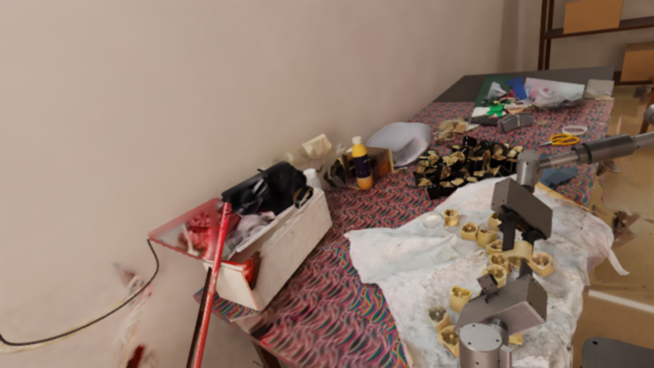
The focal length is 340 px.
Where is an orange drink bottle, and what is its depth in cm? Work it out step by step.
Pixel: (357, 154)
Edge pixels: (357, 144), (366, 187)
Size in the image = √((366 - 357)² + (187 - 144)²) = 44 px
Real size ≈ 19.5 cm
Distance = focal length · real size / size in the image = 340 · 19.5 / 44 = 150.7 cm
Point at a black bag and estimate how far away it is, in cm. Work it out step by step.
Pixel: (268, 194)
Edge pixels: (256, 174), (280, 219)
Size in the image = √((280 - 256)² + (219 - 174)²) = 51 px
Real size ≈ 16.8 cm
Distance = focal length · real size / size in the image = 340 · 16.8 / 51 = 112.0 cm
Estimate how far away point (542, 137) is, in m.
1.509
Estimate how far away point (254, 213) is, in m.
1.058
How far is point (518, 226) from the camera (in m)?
0.804
